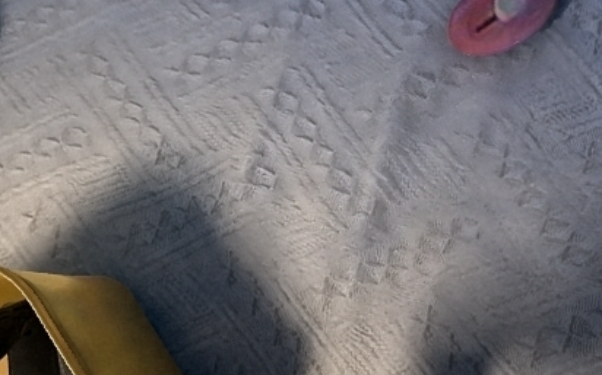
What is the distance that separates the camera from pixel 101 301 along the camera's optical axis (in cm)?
16.6

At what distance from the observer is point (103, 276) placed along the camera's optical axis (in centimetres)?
19.0

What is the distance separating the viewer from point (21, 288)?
0.137 meters

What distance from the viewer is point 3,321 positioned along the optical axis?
0.140m

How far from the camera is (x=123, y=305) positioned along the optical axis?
0.176 metres

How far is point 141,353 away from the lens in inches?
6.39

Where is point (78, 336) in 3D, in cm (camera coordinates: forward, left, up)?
(14.1, 7.6, -5.6)

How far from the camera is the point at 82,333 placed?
0.144 metres

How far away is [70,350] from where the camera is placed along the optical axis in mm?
132

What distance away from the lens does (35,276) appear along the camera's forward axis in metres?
0.151
